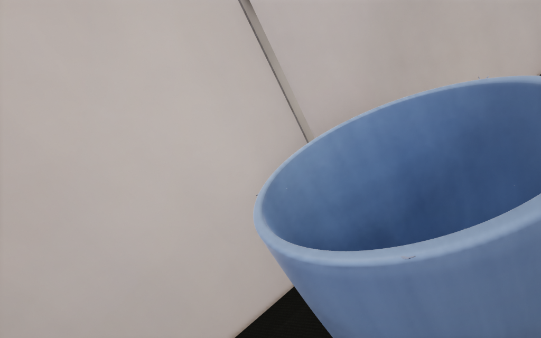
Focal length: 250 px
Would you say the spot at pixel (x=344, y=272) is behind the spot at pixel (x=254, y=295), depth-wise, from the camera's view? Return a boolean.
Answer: False
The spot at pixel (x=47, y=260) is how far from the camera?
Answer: 138 mm.
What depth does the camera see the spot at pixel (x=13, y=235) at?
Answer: 131 mm.
